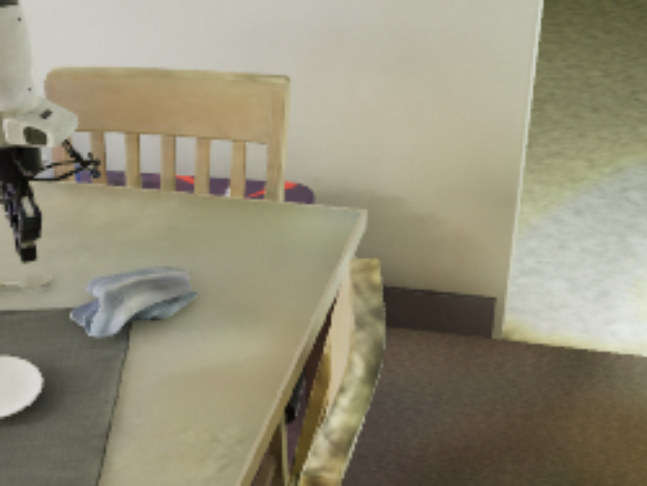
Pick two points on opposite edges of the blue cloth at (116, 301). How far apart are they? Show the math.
Actual span ≈ 17.5 cm
Endpoints: (70, 317), (188, 278)
Apparent span = √((188 − 70)² + (317 − 278)²) = 124 px
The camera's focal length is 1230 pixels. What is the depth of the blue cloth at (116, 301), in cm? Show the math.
Distance = focal length × actual span / apparent span = 1230 × 17.5 / 124 = 173.6 cm
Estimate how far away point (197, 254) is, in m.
1.833
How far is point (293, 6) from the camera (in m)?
2.616
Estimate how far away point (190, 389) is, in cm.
156.0
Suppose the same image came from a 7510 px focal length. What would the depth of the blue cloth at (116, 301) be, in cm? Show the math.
Distance = focal length × actual span / apparent span = 7510 × 17.5 / 124 = 1059.9 cm
